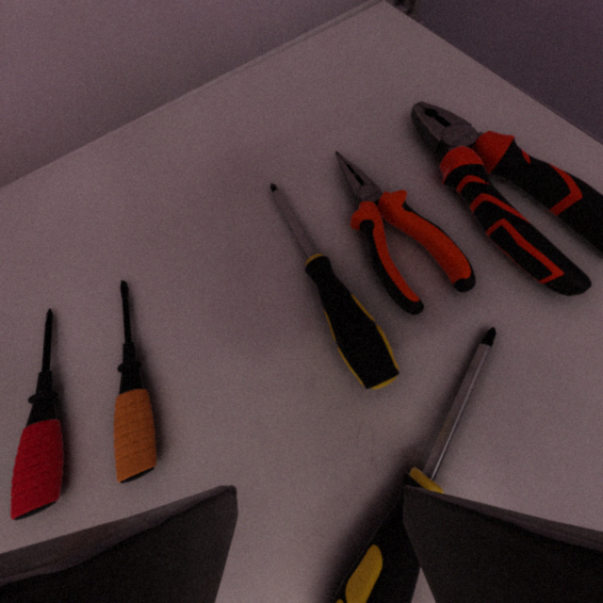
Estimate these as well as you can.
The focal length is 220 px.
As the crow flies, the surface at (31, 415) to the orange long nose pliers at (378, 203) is 316 mm.
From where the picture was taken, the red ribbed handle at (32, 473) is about 147 mm away.
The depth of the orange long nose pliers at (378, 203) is 179 mm.
